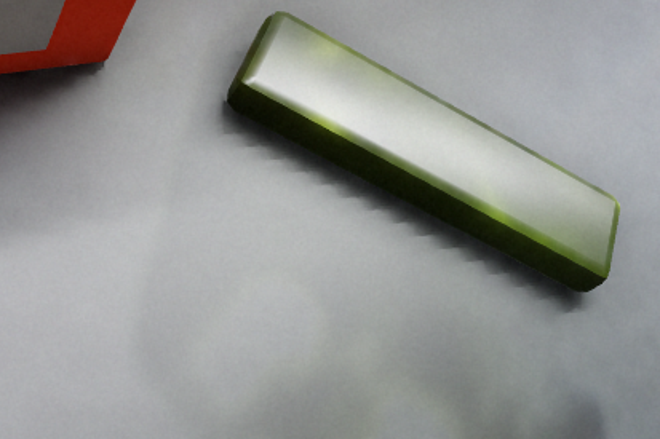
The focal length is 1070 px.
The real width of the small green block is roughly 2 cm.
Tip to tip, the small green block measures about 8 cm.
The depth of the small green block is 21 cm.
